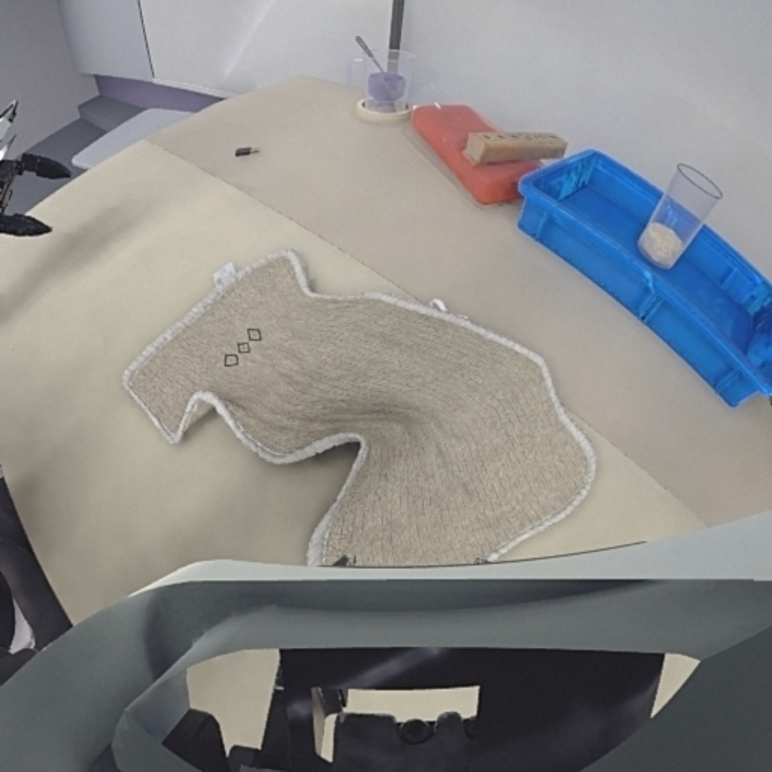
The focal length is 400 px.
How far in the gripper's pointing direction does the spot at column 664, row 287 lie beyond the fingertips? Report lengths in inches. 9.0 inches
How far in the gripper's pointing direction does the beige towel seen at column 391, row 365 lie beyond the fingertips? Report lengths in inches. 7.4 inches
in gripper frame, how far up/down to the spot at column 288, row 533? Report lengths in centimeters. 7.5 centimeters down
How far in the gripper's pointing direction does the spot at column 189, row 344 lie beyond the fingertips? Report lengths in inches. 8.1 inches
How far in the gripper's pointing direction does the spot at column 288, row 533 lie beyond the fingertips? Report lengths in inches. 4.1 inches
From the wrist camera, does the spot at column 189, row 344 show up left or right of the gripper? left
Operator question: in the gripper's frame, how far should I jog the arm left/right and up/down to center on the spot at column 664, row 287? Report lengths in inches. 10.3 inches right / 3.5 inches up
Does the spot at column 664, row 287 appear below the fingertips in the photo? no
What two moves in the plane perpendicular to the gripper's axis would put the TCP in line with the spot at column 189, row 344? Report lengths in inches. 7.0 inches left / 1.3 inches up
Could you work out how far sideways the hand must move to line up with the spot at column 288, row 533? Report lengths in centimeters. 7.6 centimeters left
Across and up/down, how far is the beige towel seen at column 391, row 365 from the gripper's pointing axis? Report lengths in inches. 0.2 inches left / 0.7 inches up
